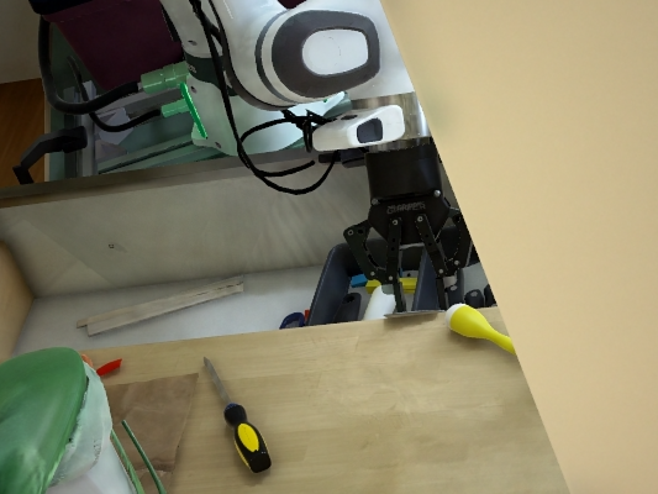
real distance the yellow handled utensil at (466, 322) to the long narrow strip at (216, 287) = 0.58 m
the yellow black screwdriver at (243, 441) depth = 2.66 m
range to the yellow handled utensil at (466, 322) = 2.69 m
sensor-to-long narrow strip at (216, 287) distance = 3.21 m
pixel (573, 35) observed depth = 1.59 m
